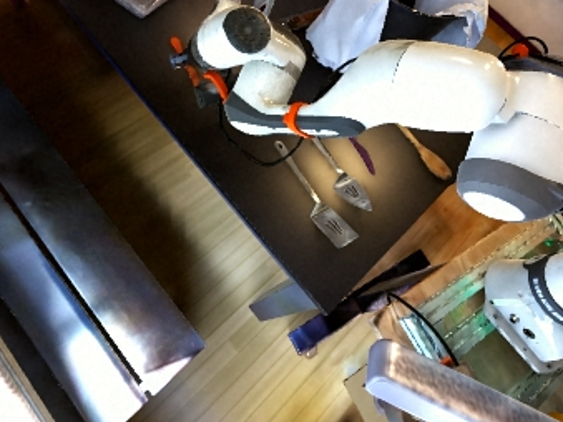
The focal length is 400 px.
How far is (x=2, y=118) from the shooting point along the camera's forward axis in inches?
42.32

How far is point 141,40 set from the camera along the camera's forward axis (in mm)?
894

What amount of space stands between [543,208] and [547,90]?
0.136 metres

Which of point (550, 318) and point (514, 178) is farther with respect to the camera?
point (550, 318)

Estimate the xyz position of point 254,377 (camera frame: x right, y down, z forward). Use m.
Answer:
(-0.093, 0.560, 1.471)

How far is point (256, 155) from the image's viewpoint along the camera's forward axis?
87.7cm

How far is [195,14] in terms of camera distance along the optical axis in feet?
3.116

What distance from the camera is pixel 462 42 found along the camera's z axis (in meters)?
0.894

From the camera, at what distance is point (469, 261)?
0.933 metres

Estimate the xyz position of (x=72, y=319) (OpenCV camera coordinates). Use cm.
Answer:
(-50.0, 25.0, 99.1)

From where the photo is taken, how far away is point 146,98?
2.810 feet

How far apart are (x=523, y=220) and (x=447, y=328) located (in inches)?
18.42

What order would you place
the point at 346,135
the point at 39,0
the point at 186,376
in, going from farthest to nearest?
the point at 39,0 → the point at 186,376 → the point at 346,135

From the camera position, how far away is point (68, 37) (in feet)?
5.467

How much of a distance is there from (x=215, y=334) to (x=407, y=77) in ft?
4.062

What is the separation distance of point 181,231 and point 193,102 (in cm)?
76.4

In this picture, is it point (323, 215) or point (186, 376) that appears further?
point (186, 376)
